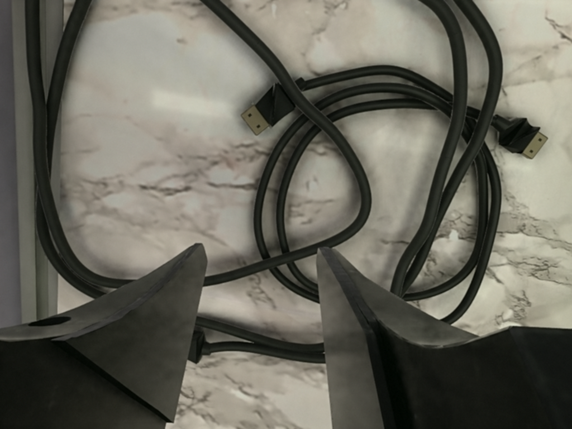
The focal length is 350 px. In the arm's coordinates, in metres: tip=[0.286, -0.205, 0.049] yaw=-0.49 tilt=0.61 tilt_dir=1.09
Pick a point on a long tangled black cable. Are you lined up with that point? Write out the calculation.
Long tangled black cable: at (424, 238)
Spot straight below the gripper: (269, 199)
Gap right in the image ≈ 0.084 m
Gap up in the image ≈ -0.013 m
Image right, in the arm's axes = (cos(yaw), sin(yaw)) = (cos(-0.49), sin(-0.49)) = (0.882, -0.471)
Image up, in the arm's axes = (-sin(yaw), cos(yaw)) = (0.471, 0.882)
Move = gap right × image right + gap up × image up = 0.084 × (0.882, -0.471) + (-0.013) × (0.471, 0.882) = (0.068, -0.051) m
Goal = tip + move = (0.286, -0.205) + (0.068, -0.051) = (0.354, -0.256) m
Length of the move = √(0.068² + (-0.051)²) = 0.085 m
Lined up (within 0.02 m)? 0.085 ≥ 0.02, so no
